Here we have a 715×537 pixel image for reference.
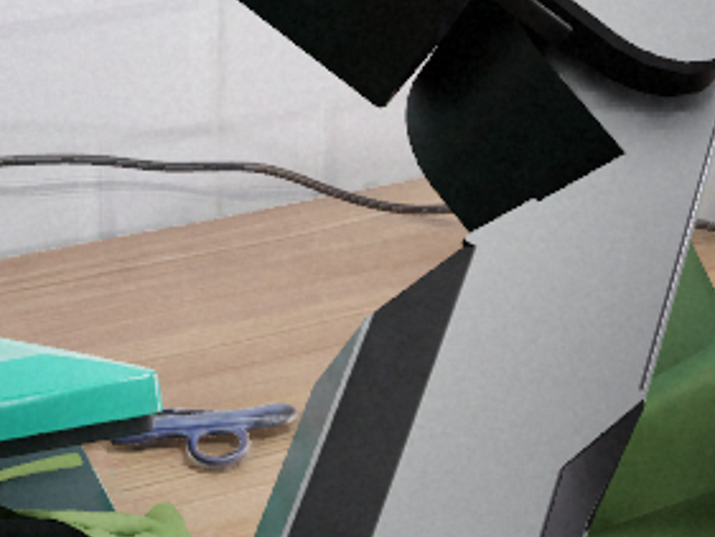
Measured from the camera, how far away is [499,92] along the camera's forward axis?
0.913 m

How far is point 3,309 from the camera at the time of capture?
60.64 inches

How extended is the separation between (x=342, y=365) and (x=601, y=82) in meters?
0.154

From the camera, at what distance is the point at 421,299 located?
0.818 m

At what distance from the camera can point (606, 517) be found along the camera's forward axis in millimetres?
1250

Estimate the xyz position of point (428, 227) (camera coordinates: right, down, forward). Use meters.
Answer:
(0.046, -0.026, 1.645)

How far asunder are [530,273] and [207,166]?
0.735 metres

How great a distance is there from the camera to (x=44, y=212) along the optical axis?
63.98 inches

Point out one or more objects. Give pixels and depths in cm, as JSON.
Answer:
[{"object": "blue thread snips", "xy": [220, 421], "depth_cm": 142.9}, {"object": "dark power cord", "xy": [408, 209], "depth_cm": 157.8}]

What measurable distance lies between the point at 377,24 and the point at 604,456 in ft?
0.654

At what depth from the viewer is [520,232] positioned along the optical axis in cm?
84.0

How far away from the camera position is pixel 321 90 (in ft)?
5.476

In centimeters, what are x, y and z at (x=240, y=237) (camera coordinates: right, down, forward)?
(-7.5, -2.0, 162.4)

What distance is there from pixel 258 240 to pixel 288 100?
102 millimetres

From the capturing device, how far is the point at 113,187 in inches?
64.47
